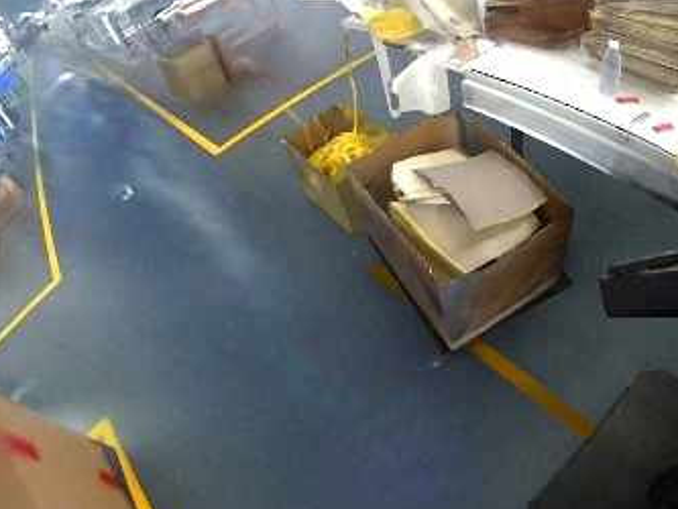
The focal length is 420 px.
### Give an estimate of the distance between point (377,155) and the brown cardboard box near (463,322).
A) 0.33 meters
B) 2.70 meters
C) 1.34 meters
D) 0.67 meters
D

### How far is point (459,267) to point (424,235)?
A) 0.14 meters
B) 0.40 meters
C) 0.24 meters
A

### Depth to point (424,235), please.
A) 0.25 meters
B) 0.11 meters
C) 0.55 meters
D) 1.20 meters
D

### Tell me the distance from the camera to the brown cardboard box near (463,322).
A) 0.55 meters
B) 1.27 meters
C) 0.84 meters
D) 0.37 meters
B

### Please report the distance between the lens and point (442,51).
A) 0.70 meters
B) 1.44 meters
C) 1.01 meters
B

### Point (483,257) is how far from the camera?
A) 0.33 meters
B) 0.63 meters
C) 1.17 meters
C

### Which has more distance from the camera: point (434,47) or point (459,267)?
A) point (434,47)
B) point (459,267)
A

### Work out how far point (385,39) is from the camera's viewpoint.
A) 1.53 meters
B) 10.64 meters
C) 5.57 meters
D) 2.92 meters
A

